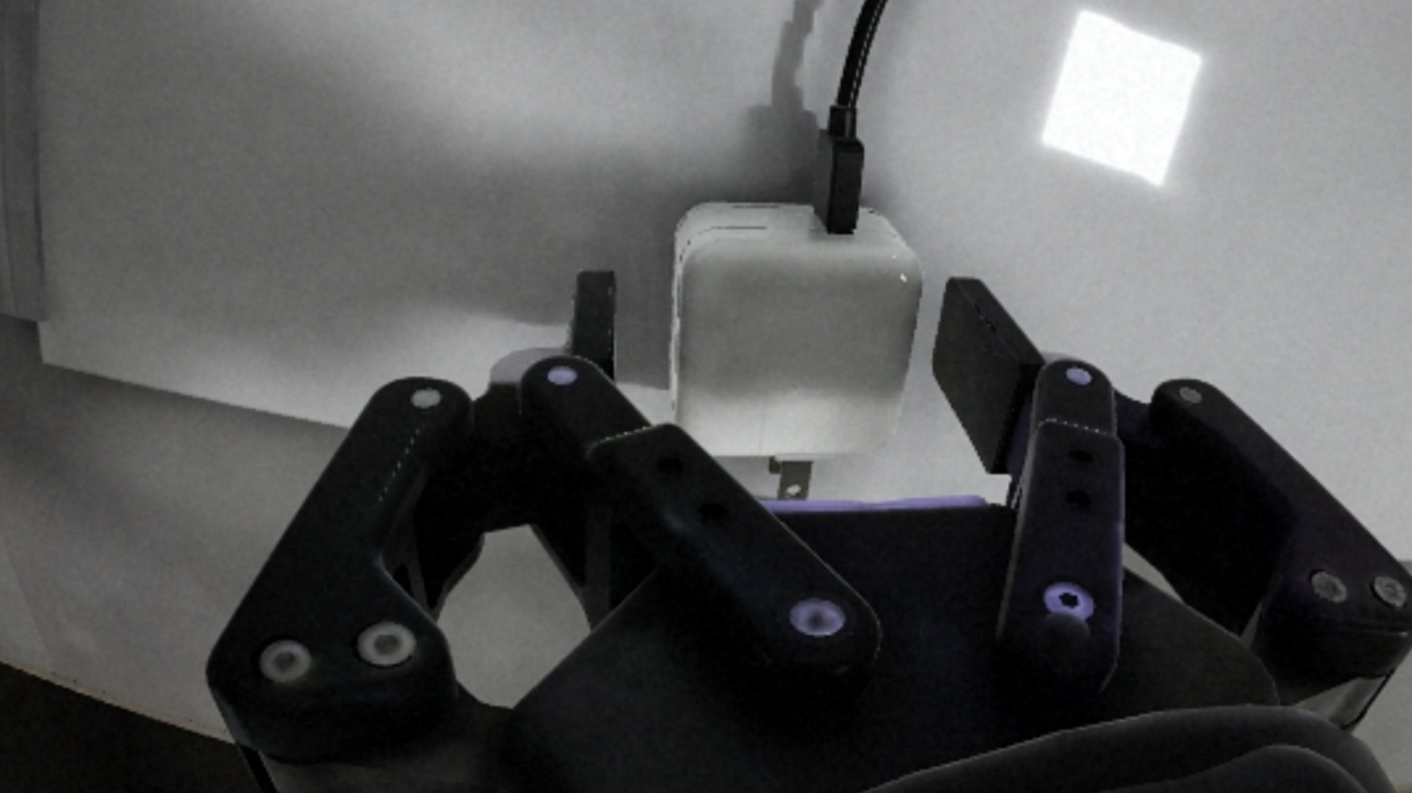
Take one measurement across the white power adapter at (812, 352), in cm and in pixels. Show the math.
Real span ≈ 4.5 cm
Edges: (669, 345), (908, 358)
Span in pixels = √((908 - 669)² + (358 - 345)²) = 239 px
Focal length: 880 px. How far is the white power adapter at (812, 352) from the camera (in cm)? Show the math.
Depth = focal length × real span / span in pixels = 880 × 4.5 / 239 = 16.6 cm
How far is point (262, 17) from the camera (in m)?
0.154
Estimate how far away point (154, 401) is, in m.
0.204
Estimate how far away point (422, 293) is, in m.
0.181
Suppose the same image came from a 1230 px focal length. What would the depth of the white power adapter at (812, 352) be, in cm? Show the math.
Depth = focal length × real span / span in pixels = 1230 × 4.5 / 239 = 23.2 cm
